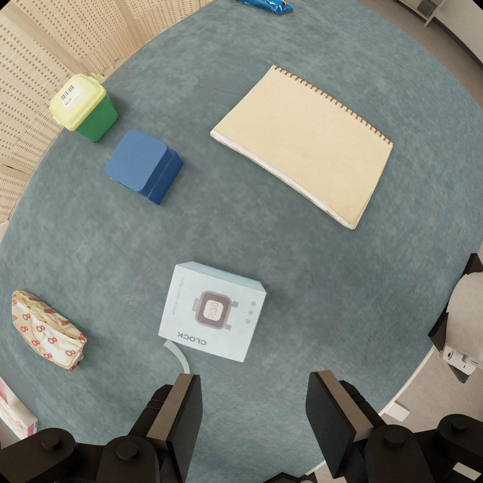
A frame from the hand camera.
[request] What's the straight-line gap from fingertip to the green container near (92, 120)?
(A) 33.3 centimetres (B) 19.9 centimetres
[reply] (A)
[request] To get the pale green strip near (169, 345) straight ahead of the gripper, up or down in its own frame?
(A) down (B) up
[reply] (A)
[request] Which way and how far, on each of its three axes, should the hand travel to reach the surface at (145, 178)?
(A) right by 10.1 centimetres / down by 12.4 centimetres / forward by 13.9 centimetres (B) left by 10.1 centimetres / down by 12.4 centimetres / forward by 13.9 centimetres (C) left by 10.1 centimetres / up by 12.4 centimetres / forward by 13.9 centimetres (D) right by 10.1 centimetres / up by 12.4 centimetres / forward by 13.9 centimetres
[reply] (C)
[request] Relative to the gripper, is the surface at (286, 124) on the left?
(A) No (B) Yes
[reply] (A)
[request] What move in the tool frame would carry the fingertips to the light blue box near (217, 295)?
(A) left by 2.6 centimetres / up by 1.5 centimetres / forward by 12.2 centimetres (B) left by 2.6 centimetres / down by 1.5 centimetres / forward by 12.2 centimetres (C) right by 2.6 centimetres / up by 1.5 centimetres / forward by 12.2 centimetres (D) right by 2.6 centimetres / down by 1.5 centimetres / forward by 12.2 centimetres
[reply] (A)
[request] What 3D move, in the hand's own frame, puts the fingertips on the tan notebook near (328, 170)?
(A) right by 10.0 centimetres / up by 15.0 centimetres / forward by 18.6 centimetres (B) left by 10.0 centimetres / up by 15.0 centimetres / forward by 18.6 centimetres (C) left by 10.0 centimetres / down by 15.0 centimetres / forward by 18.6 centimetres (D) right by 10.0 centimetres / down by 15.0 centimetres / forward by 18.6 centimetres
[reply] (A)
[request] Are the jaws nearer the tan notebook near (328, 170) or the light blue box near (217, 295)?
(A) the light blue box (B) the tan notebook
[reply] (A)
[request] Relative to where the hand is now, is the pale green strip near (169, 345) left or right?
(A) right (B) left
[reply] (B)
